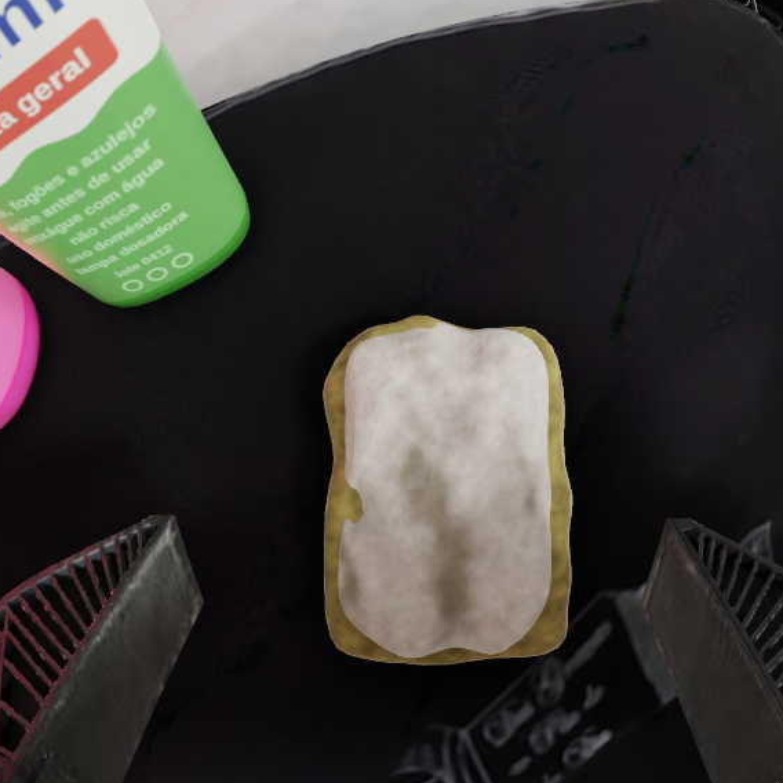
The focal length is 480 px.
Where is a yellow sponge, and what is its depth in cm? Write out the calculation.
Pixel: (490, 426)
Edge pixels: (328, 490), (570, 489)
Size in pixels = sqrt((570 - 328)**2 + (490 - 489)**2) = 242 px
Real size ~ 6.2 cm
Depth = focal length * real size / size in pixels = 480 * 6.2 / 242 = 12.3 cm
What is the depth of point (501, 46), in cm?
19.2
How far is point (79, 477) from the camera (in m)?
0.136
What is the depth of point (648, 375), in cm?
14.6
